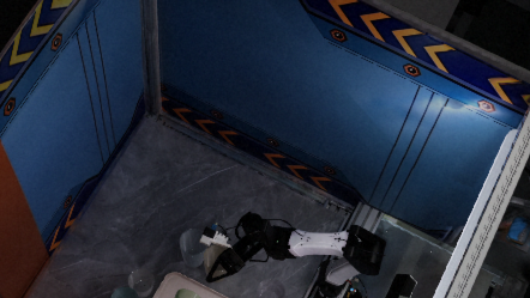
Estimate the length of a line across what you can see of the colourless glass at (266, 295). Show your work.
Physical span ≈ 8.7 cm
Opposite edges: (256, 295), (285, 295)
Span in pixels = 285 - 256 = 29 px
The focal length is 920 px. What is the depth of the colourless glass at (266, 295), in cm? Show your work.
Depth = focal length · physical span / span in pixels = 920 · 8.7 / 29 = 276.0 cm
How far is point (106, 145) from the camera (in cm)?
276.9
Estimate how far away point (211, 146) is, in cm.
297.9
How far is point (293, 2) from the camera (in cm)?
218.3
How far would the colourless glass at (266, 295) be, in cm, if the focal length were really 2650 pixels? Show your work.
Depth = focal length · physical span / span in pixels = 2650 · 8.7 / 29 = 795.0 cm
